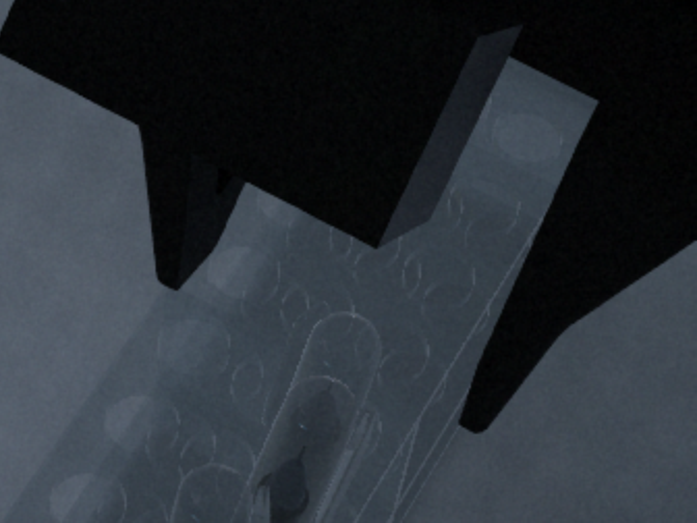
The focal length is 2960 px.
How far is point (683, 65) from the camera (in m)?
0.338
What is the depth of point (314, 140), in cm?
27.6
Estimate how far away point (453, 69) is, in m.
0.272
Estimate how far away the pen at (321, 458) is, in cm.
40.1
